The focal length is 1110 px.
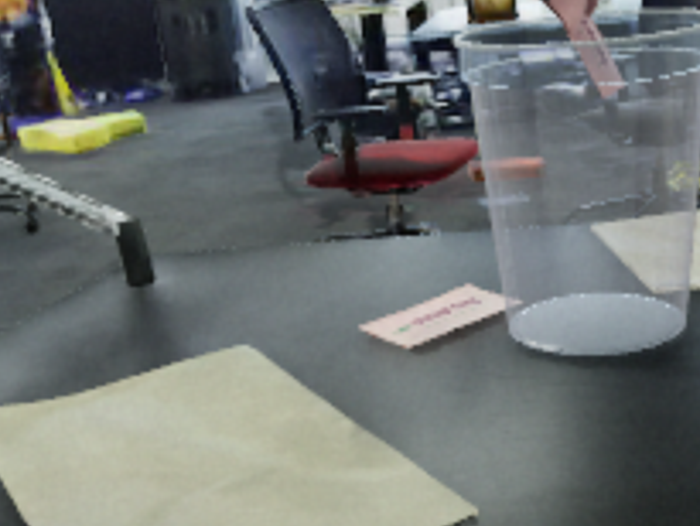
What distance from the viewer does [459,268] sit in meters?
0.52

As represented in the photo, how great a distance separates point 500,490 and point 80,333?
24.2cm

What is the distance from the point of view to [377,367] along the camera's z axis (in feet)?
1.36

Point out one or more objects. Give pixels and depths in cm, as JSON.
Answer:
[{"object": "pink packet", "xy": [571, 1], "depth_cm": 37.6}, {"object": "clear plastic cup", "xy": [602, 114], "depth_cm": 36.1}, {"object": "beige napkin", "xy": [288, 483], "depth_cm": 32.9}]

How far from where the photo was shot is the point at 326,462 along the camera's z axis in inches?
13.32

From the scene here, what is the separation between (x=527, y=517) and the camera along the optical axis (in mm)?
297

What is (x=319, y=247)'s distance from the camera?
58.0cm

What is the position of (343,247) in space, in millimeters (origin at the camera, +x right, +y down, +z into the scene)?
(-3, -7, 575)

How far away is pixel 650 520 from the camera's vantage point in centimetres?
28.8

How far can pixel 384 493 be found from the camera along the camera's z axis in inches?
12.42

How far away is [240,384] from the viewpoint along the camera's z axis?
16.00 inches

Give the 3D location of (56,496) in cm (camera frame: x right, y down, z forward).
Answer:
(-8.9, 7.1, 33.6)
